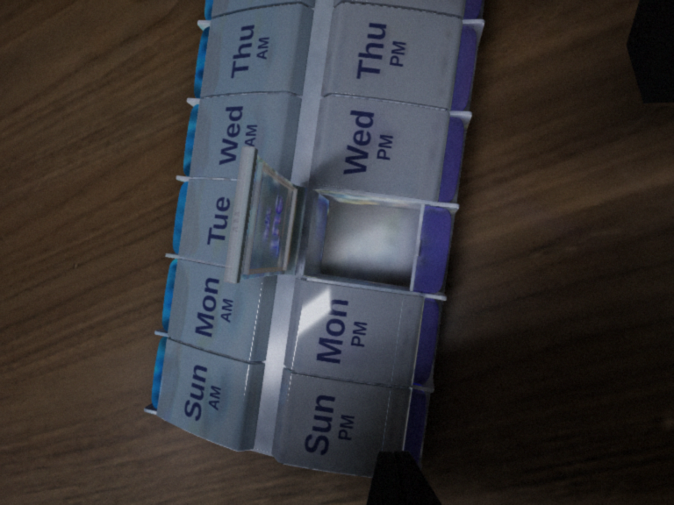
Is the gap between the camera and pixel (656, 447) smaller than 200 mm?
Yes.

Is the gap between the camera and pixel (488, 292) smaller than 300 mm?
Yes.

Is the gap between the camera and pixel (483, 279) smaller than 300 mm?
Yes.

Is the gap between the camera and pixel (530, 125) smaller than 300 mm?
Yes.

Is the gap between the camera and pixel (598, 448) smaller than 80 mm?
No.

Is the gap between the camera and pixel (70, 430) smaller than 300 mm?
Yes.

